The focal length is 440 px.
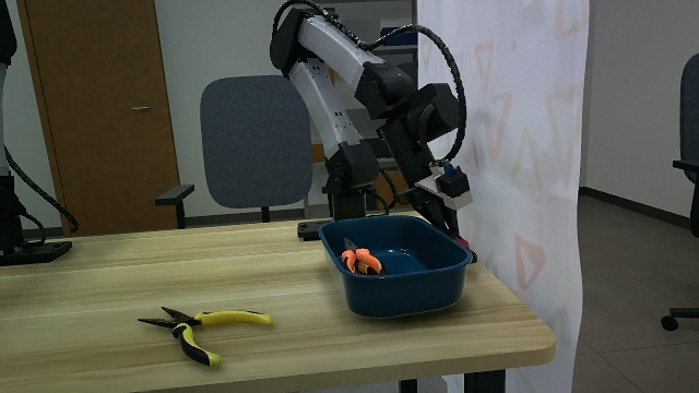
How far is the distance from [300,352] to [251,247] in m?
0.368

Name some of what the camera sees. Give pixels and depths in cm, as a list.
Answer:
- dark blue storage box [411, 259]: 67.2 cm

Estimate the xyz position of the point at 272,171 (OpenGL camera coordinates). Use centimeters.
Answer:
(-33.1, 10.6, -189.1)

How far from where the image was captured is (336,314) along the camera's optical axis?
0.518 meters

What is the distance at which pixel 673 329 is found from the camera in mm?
1785

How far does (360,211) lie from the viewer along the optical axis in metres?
0.804

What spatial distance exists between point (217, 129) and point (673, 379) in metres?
1.927

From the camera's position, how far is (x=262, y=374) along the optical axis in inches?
16.17

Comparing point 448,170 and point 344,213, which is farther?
point 344,213

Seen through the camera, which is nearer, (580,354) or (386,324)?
(386,324)

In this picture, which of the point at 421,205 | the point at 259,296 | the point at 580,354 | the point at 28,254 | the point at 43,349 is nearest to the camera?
the point at 43,349

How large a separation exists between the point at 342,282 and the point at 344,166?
29.5 centimetres

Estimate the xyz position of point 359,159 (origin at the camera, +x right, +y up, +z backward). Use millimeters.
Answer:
(18, 64, -770)

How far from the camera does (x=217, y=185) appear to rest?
6.151ft

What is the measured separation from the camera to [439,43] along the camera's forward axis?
563 mm

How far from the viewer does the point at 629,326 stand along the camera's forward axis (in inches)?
72.43

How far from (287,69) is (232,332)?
524 mm

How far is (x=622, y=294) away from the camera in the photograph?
213.1 centimetres
